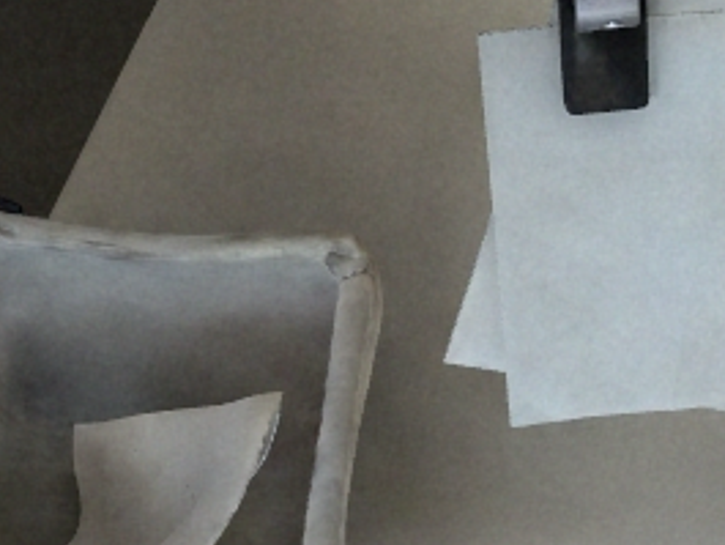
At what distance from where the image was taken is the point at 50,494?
678mm

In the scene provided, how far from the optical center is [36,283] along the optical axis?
0.665 metres

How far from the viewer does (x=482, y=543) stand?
66.9cm

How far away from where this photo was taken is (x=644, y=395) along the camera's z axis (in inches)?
22.05

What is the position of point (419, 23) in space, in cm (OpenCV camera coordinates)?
(2.2, -9.5, 77.2)

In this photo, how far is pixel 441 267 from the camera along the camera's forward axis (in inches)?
28.37

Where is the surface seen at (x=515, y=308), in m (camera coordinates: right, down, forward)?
(0.041, 0.010, 0.541)

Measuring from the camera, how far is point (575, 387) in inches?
21.94

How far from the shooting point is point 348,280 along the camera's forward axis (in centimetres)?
61.6

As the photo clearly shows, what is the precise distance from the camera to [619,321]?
0.546 metres

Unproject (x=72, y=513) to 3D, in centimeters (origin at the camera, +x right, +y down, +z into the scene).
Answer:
(-9.5, 8.0, 67.4)

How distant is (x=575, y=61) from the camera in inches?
19.64
